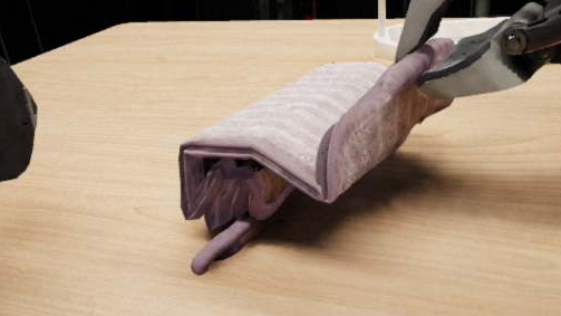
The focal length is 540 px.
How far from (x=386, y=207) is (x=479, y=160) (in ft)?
0.24

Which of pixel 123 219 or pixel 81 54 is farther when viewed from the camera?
pixel 81 54

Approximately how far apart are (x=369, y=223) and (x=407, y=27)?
92mm

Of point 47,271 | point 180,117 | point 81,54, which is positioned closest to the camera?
point 47,271

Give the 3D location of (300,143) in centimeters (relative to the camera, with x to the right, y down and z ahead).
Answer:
(0.8, -0.6, 21.8)

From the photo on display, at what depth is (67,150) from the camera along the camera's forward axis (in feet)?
1.20

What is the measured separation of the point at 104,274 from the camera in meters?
0.24

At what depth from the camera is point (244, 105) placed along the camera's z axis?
0.42m

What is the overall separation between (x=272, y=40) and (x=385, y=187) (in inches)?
13.89

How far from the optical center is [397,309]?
0.657 feet

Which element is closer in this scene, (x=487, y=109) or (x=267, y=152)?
(x=267, y=152)

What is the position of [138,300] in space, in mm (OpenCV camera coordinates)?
(-57, 58, 218)

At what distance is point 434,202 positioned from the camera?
266 mm

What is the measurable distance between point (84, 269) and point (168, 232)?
0.04 meters

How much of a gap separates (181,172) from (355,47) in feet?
1.14

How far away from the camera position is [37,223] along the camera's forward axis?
0.920 ft

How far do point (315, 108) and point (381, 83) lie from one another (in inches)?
1.50

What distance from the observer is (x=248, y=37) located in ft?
2.05

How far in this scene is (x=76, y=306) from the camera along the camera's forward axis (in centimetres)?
21.8

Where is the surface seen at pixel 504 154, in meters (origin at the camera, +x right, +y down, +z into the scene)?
(0.127, -0.002, 0.305)

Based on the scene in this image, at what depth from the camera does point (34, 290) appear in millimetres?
230

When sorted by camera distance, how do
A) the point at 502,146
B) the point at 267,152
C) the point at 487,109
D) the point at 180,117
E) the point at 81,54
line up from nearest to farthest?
the point at 267,152 → the point at 502,146 → the point at 487,109 → the point at 180,117 → the point at 81,54

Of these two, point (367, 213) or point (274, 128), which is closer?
point (274, 128)
